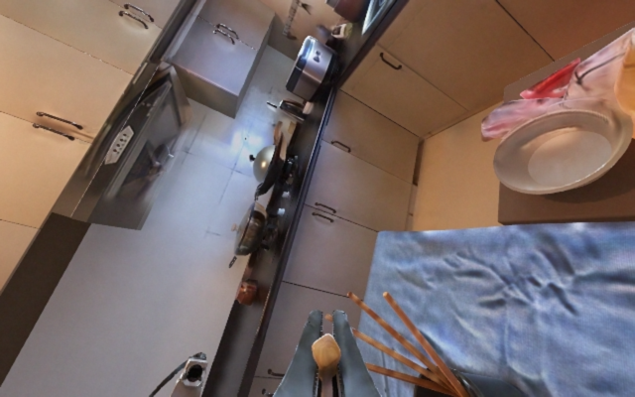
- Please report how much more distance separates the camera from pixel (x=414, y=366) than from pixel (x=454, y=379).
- 3.4 cm
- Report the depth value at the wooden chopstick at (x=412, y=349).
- 24.0 cm
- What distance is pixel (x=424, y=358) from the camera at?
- 23.9 cm
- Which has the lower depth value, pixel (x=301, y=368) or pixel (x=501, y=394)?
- pixel (x=301, y=368)
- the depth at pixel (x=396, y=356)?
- 25.3 cm
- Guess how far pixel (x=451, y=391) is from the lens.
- 24.3 cm
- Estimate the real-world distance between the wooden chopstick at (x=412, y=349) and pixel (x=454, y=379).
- 4.1 cm
